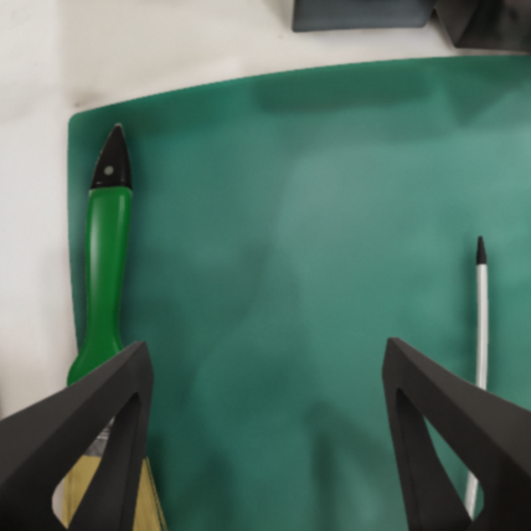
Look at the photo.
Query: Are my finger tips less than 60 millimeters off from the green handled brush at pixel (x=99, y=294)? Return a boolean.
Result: false
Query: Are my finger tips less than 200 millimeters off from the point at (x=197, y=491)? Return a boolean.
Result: true
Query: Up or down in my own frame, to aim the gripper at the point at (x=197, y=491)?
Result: down
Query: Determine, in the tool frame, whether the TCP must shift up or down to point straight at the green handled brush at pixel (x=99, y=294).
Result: down
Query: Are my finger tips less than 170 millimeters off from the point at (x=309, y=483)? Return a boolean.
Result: true
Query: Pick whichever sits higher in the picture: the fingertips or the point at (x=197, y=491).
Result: the fingertips
